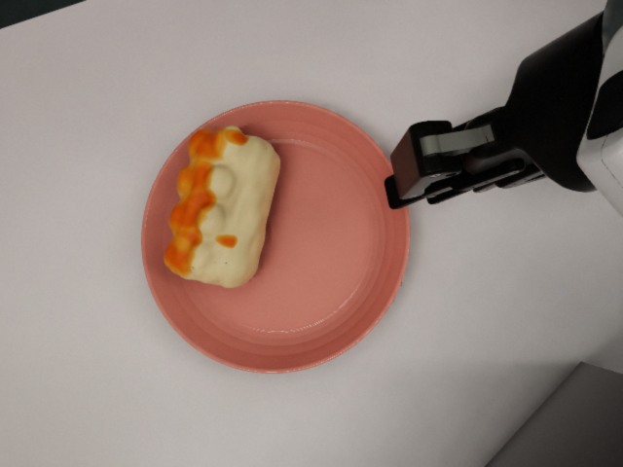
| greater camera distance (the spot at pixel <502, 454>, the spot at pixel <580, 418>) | the spot at pixel <502, 454> |
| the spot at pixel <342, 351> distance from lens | 408 millimeters |
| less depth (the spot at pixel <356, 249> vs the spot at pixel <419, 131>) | the spot at pixel <419, 131> |
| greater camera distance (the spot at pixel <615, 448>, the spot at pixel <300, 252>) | the spot at pixel <300, 252> |
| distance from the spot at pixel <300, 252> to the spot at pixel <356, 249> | 42 millimeters |
